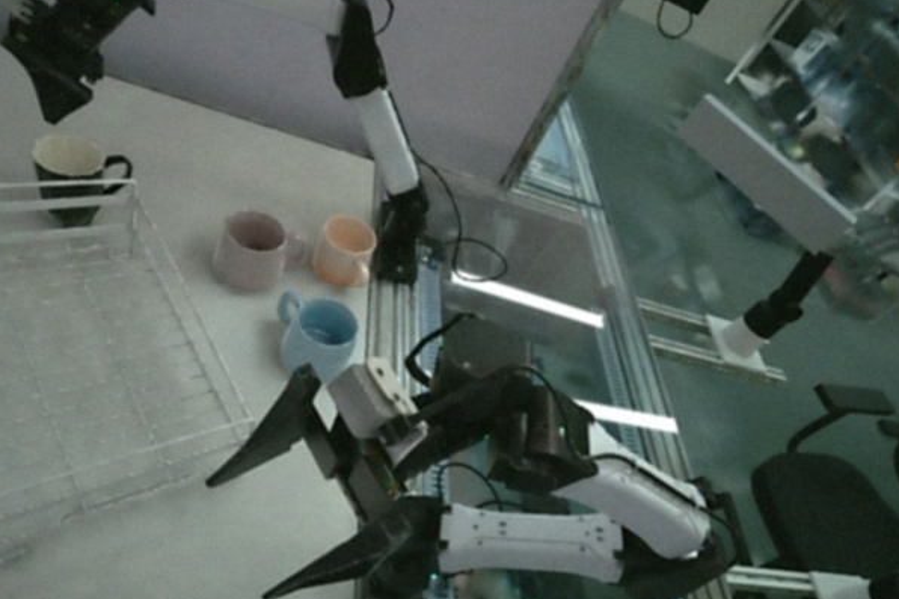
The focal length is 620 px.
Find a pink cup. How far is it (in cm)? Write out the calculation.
Position in the image: (355, 239)
Edge pixels: (338, 286), (350, 216)
Apparent size = √((350 - 338)² + (286 - 216)²) = 71 px
Physical size ≈ 11.9 cm
Depth = focal length × physical size / apparent size = 620 × 11.9 / 71 = 103.9 cm
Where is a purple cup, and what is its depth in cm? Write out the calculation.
Position in the image: (242, 266)
Edge pixels: (240, 291), (275, 219)
Apparent size = √((275 - 240)² + (291 - 219)²) = 80 px
Physical size ≈ 12.4 cm
Depth = focal length × physical size / apparent size = 620 × 12.4 / 80 = 96.1 cm
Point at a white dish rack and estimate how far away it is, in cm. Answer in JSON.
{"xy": [29, 205], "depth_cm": 78.1}
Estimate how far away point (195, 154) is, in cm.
110.7
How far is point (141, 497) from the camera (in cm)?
67.7
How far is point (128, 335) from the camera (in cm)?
84.7
